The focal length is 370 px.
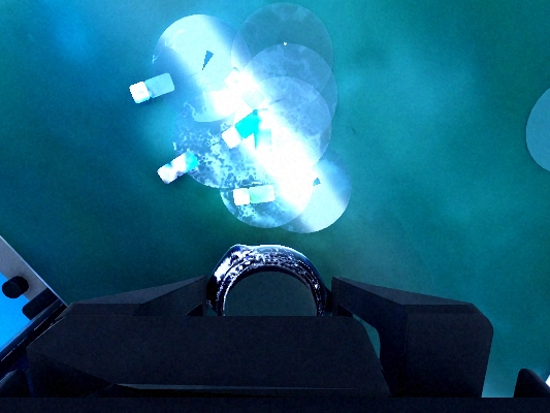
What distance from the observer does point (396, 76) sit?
16.3cm

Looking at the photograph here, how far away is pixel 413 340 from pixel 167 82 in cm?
13.9

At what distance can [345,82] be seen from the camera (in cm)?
16.4

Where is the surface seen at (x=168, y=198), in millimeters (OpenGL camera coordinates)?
(-52, 4, -179)

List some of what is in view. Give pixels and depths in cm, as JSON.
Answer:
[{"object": "round film", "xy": [303, 107], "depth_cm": 16.2}]

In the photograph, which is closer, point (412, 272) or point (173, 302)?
point (173, 302)

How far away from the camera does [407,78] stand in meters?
0.16

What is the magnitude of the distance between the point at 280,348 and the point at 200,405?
20mm

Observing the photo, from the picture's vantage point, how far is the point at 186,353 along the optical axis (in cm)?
7.4

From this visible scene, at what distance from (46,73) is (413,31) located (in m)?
0.16

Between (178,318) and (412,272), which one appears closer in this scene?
(178,318)

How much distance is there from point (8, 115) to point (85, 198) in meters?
0.05

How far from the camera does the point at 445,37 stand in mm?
159

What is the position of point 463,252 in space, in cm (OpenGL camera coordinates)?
(9.3, -2.3, -18.5)

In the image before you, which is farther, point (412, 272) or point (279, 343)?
point (412, 272)

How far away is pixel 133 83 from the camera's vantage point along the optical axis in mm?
164

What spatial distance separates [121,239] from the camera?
0.18 metres

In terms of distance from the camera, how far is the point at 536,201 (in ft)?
0.58
